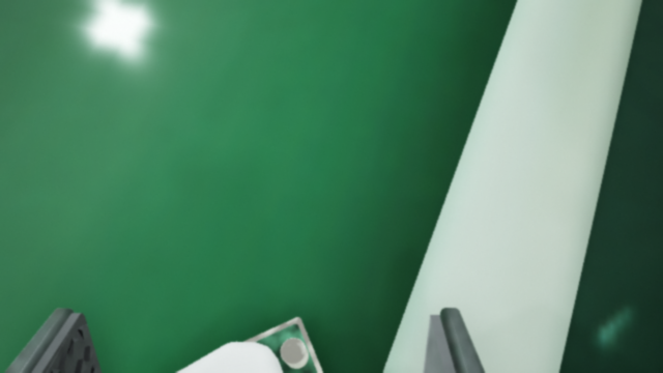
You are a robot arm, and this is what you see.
The left-right offset of pixel (x=175, y=223) with respect to the end effector is 3.0 centimeters left.
The left-right offset of pixel (x=318, y=6) with respect to the end effector is 1.1 centimeters right.
The left-right offset of pixel (x=315, y=331) with respect to the end effector is 1.2 centimeters right.
